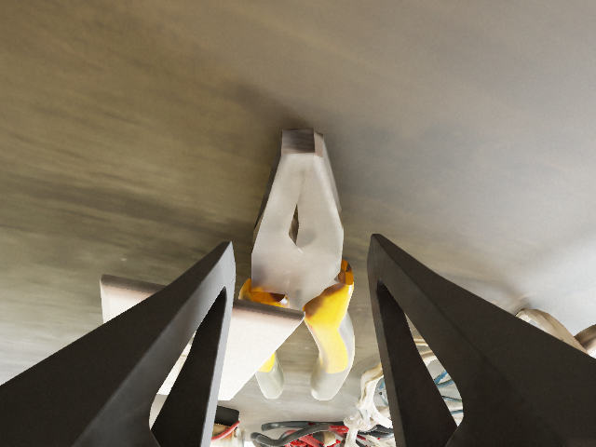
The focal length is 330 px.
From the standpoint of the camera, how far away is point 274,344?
134mm

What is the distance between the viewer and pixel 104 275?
105 millimetres

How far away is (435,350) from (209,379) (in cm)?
5.9

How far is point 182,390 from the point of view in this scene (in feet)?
0.28

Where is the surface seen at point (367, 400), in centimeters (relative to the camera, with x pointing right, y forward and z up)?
(4.7, 22.3, -12.0)

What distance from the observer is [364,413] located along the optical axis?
10.01 inches

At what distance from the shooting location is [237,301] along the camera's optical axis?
0.12 m

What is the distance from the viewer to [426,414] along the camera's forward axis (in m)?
0.08

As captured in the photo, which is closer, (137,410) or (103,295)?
(137,410)

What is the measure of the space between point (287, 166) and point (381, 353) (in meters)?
0.06

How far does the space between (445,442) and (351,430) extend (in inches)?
9.09

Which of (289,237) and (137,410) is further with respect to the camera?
(289,237)

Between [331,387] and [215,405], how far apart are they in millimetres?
131

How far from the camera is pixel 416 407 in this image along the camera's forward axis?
0.08 m

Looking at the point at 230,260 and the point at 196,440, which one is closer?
the point at 196,440

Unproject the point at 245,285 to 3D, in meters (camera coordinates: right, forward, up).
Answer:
(-0.021, 0.130, -0.024)

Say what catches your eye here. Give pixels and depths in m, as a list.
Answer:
- white cord (352, 425): 0.271 m
- black cable coil (326, 434): 0.363 m

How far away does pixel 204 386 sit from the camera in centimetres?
8.7
